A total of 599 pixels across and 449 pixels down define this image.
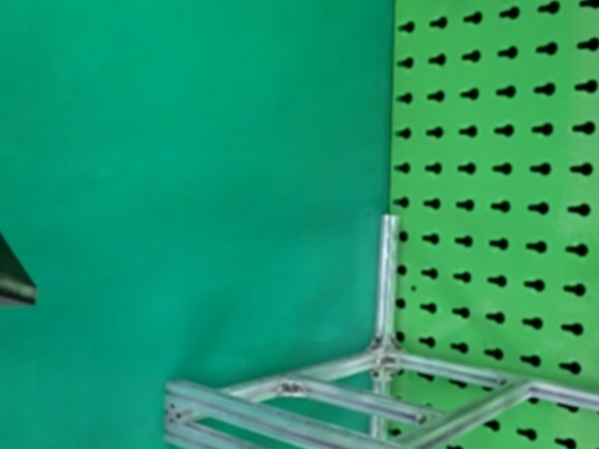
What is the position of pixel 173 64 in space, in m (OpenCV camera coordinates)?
(-0.122, -0.155, 0.654)

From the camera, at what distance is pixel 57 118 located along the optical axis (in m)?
0.56

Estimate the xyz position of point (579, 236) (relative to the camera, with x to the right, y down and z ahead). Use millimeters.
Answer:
(348, 16, 828)

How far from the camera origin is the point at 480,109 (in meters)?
0.90

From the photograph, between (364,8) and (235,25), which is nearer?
(235,25)

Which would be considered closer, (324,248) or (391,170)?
(324,248)

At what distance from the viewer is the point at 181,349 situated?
68.1cm

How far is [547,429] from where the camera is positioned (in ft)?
2.83

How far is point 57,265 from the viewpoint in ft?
1.85

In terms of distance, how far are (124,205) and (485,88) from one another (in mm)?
522

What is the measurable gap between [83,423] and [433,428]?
1.061 feet

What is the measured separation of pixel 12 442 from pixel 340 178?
1.681 ft

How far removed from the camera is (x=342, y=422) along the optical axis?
3.035ft

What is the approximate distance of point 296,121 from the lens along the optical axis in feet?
2.65

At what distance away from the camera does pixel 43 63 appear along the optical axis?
547 mm

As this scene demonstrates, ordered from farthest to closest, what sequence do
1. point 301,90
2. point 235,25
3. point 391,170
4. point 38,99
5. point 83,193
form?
point 391,170
point 301,90
point 235,25
point 83,193
point 38,99

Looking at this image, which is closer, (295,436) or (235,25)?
(295,436)

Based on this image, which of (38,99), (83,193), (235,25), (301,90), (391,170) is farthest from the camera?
(391,170)

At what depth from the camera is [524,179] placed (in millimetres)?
868

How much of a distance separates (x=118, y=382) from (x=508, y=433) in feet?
1.79

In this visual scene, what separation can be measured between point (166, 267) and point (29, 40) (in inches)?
9.51

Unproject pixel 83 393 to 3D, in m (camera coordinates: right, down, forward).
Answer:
(-0.193, 0.151, 0.591)

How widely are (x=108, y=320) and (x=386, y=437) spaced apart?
537mm
